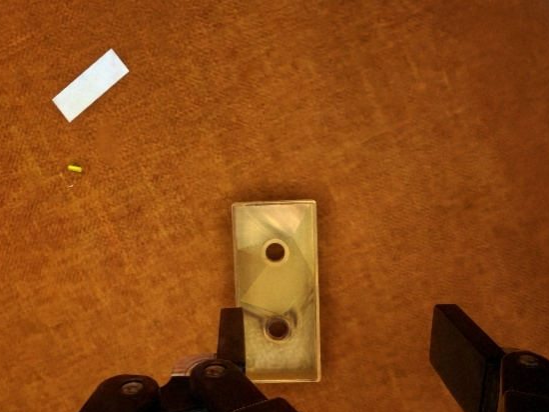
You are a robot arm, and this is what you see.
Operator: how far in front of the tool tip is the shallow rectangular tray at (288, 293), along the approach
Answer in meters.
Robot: ~0.077m
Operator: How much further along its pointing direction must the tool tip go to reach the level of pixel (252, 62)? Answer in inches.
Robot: ~3.8in
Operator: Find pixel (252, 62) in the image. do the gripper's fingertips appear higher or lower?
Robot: lower
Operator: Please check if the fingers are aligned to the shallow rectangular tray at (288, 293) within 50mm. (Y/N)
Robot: Y
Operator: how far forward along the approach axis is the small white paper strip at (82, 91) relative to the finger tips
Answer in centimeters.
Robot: ~9.5cm
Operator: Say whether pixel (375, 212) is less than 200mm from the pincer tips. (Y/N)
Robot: Y
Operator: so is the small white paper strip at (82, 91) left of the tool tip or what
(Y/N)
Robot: Y
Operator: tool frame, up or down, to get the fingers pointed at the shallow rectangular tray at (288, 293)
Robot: down
